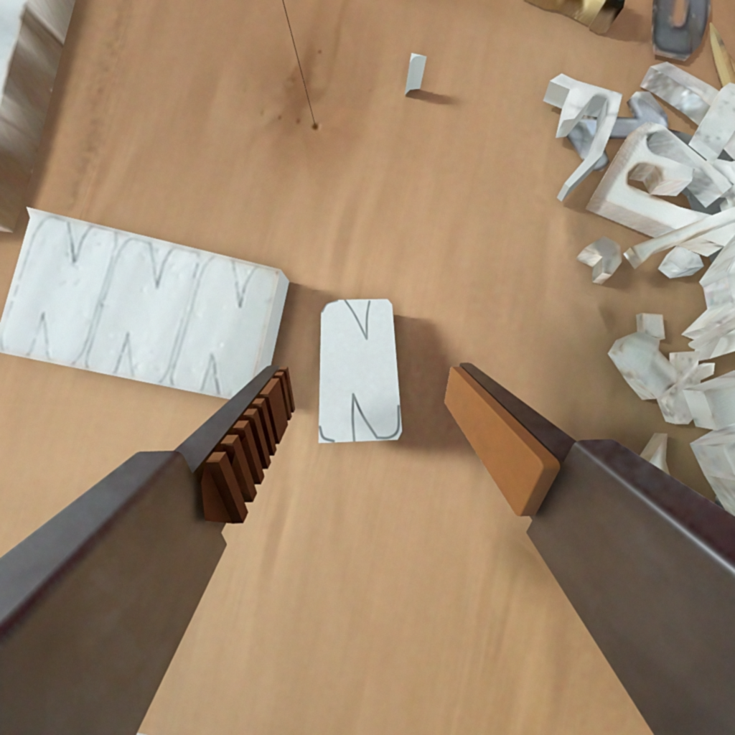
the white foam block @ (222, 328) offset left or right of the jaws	6.6 centimeters to the left.
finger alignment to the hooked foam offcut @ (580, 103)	11.2 centimeters to the right; 11.3 centimeters up.
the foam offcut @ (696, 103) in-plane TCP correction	18.1 centimeters to the right; 11.7 centimeters up.
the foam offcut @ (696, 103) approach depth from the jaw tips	9.7 centimeters.
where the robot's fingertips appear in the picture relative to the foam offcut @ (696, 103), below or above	Below.
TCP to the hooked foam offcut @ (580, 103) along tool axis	9.2 centimeters.
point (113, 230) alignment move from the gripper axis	11.5 centimeters to the left; 5.1 centimeters up.
